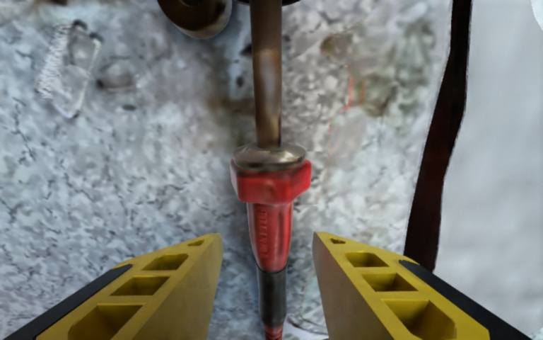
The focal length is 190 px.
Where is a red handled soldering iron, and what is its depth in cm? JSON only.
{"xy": [262, 174], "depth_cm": 6.0}
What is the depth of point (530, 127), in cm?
9.5
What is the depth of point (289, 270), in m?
0.107
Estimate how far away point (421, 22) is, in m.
0.075
